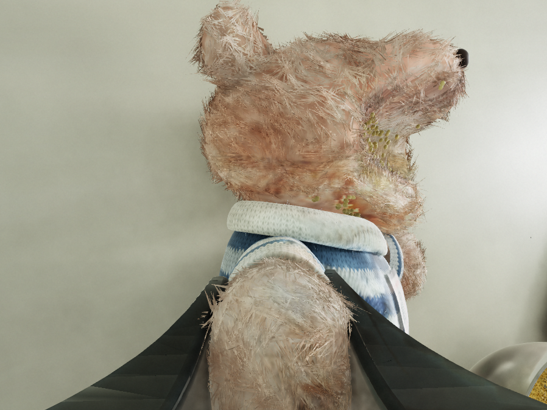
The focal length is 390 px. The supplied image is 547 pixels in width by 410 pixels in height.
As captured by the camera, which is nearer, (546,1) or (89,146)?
(89,146)

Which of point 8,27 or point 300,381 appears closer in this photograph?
point 300,381

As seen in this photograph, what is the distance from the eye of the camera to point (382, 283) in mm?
144

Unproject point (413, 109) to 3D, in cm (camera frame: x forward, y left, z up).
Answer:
(16.8, -6.1, 4.1)

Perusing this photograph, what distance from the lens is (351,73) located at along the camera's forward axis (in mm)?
146

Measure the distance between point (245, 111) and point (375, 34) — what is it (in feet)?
0.69

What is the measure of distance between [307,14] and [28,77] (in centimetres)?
18.5

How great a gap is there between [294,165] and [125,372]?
0.303 feet

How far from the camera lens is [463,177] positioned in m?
0.34

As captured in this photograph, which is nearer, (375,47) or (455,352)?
(375,47)

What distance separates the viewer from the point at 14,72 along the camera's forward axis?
188 millimetres

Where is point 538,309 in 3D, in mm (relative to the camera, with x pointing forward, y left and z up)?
(365, -245, -97)

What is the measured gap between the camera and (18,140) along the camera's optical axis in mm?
187

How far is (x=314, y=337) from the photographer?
7.4cm

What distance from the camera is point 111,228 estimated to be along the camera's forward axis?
20.3 cm

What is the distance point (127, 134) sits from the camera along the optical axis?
0.691 feet

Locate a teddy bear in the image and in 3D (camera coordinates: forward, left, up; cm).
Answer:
(348, 152), at (14.2, -2.7, 1.9)

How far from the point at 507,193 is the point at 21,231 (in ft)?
1.25
